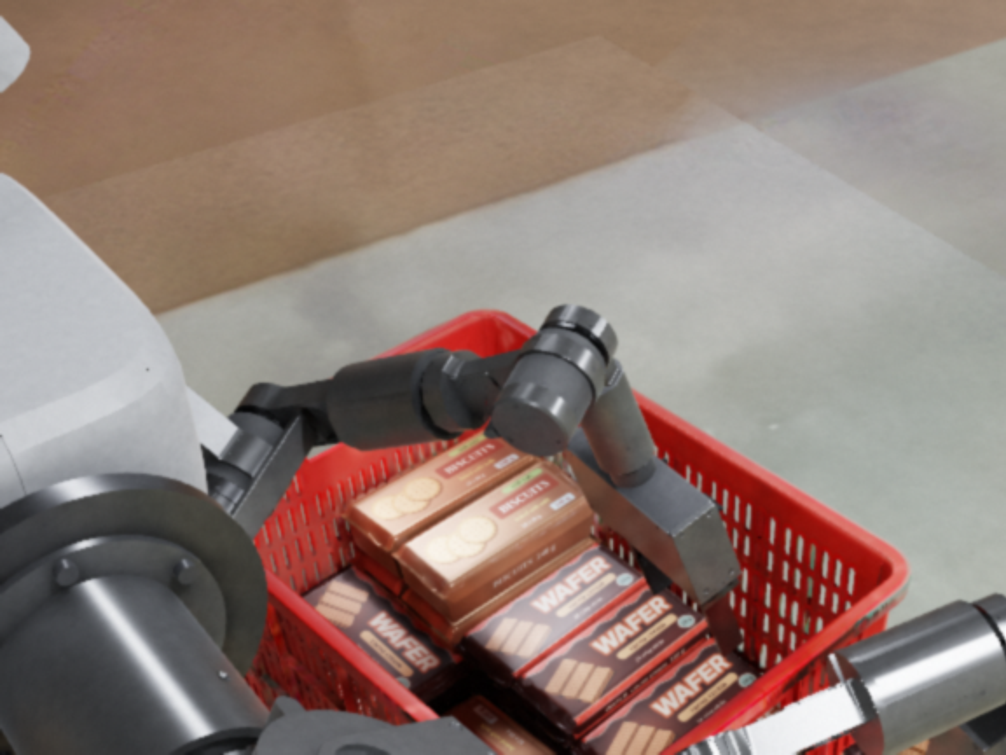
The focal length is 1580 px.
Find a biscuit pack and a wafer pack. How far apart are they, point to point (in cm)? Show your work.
Biscuit pack: at (489, 537), depth ≈ 164.3 cm
Wafer pack: at (617, 656), depth ≈ 160.3 cm
Difference across the image ≈ 17.7 cm
Depth difference = 164.3 - 160.3 = 4.0 cm
Straight-line distance = sqrt(difference across the image^2 + depth difference^2) = sqrt(17.7^2 + 4.0^2) = 18.1 cm
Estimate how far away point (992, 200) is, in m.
3.147
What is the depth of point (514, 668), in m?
1.595
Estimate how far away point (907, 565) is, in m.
1.395
